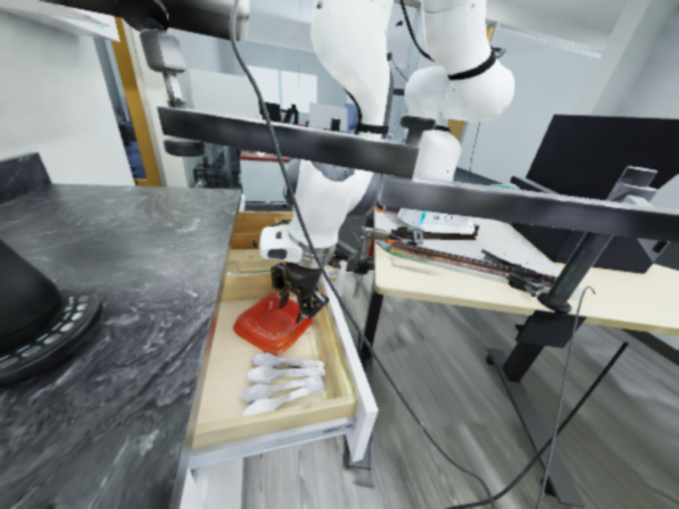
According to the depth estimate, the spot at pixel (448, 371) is 56 in from the camera.
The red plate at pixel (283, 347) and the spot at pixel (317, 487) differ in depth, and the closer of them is the red plate at pixel (283, 347).
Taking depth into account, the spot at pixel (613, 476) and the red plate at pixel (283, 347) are 60 in apart.
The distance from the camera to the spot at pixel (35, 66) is 33 in.
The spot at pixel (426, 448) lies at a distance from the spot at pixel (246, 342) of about 38 in.
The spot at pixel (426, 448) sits 42 in from the camera.
